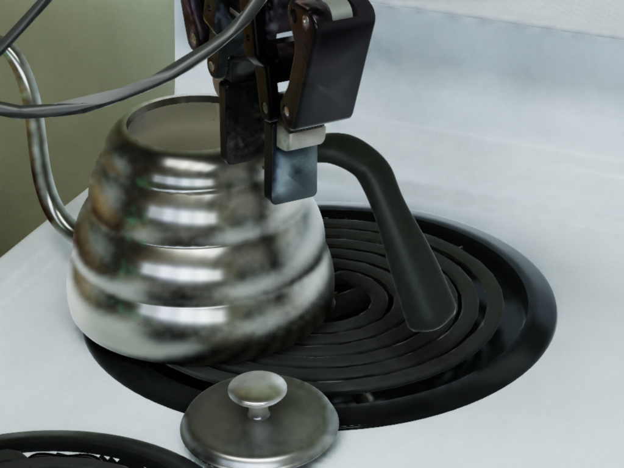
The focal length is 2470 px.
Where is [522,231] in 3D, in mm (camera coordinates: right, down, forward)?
(117, -2, 1369)

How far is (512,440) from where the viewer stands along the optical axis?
1169 mm

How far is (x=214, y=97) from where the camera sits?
4.135 ft

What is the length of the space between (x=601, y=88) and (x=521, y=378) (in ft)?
0.76

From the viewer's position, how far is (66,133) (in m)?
1.72

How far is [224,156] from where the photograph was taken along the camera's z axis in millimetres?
1064

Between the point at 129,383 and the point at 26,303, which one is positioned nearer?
the point at 129,383

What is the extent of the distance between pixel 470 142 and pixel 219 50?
0.41 metres

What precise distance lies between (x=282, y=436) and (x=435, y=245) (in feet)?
0.74

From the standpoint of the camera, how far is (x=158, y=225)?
47.19 inches

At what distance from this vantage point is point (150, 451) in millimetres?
1155

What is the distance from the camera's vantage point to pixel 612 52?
1375 millimetres

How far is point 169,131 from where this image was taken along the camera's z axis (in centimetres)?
128.1

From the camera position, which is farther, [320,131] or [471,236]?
[471,236]

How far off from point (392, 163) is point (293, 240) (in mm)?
228

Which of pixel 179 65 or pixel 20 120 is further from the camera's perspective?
pixel 20 120

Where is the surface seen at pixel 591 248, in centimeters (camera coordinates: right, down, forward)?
(15.3, 0.8, 134.8)
